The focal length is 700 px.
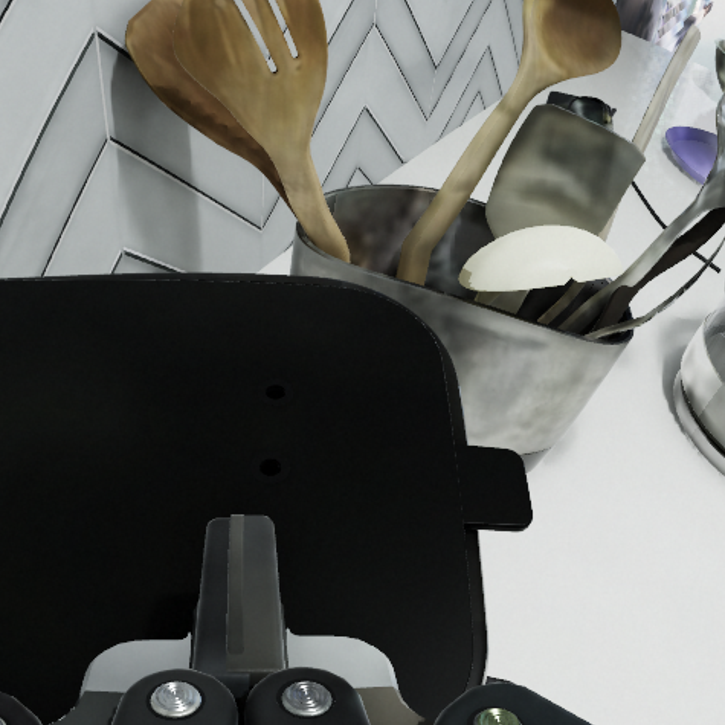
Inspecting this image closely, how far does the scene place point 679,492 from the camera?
0.496 metres

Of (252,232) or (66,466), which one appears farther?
(252,232)

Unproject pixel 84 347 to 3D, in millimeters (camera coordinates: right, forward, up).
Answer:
(-69, 166, 5)

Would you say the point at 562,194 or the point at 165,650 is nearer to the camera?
the point at 165,650

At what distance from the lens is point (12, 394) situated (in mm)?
152

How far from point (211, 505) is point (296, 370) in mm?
43

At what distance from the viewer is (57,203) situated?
360 mm

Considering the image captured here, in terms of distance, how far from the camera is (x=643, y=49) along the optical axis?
1.326 meters

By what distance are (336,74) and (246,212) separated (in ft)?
0.469

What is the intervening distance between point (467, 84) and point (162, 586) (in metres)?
0.812

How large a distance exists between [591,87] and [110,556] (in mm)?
1146

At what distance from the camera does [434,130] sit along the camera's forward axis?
2.612ft

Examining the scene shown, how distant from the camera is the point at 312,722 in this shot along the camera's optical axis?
5.8 cm

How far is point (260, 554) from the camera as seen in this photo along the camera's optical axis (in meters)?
0.091

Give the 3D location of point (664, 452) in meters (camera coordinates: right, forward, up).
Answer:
(0.240, 0.521, -0.062)

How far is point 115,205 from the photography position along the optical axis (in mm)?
403

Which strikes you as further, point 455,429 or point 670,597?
point 670,597

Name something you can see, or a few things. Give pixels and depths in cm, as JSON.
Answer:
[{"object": "white rice paddle", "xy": [538, 255], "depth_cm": 35.8}, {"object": "slotted wooden spoon", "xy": [223, 55], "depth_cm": 31.7}, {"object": "grey turner", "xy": [550, 145], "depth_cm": 40.0}]
